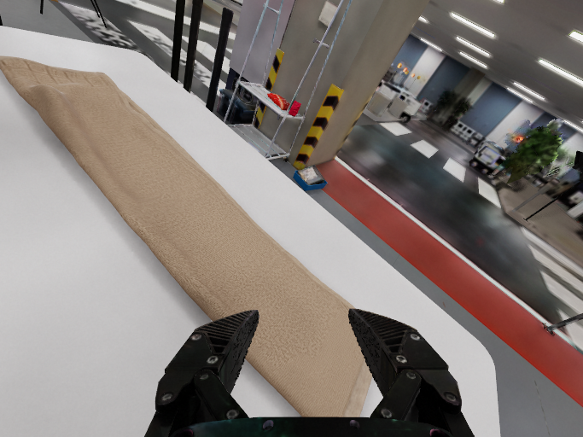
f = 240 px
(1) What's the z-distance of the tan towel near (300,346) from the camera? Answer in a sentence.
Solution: Its depth is about 29.3 centimeters.
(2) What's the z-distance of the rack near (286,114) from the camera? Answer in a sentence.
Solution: Its depth is about 188.7 centimeters.
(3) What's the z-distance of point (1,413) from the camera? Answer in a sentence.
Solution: Its depth is about 18.2 centimeters.
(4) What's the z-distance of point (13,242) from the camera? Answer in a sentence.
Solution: Its depth is about 26.6 centimeters.
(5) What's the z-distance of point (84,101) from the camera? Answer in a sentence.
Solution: Its depth is about 46.7 centimeters.
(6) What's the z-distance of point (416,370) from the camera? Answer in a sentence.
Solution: Its depth is about 10.4 centimeters.
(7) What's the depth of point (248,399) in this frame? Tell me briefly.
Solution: Maybe 24.5 centimeters.
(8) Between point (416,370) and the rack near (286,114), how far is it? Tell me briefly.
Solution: Close to 198.3 centimeters.
